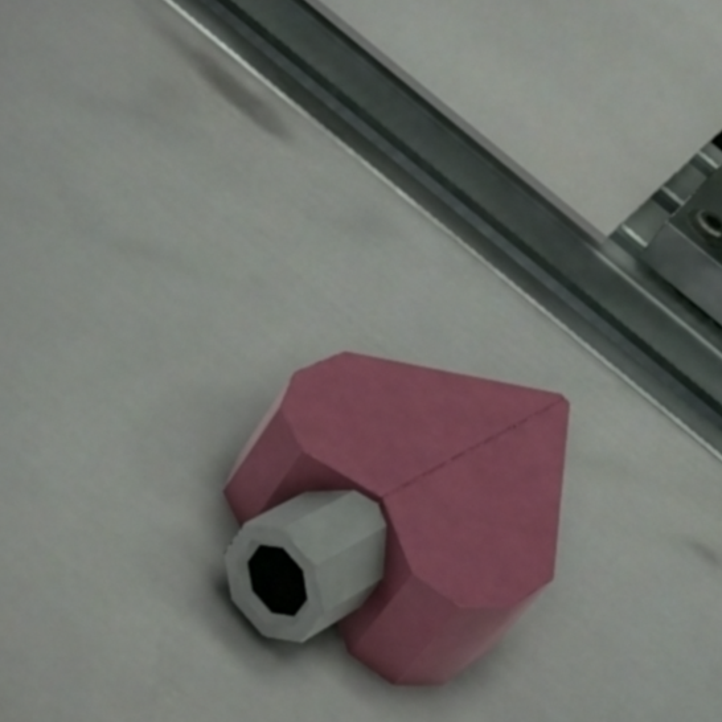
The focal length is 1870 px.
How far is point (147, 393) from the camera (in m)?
0.339
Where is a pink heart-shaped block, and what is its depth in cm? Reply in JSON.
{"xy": [368, 507], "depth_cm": 31.5}
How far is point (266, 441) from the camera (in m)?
0.321
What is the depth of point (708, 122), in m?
0.518
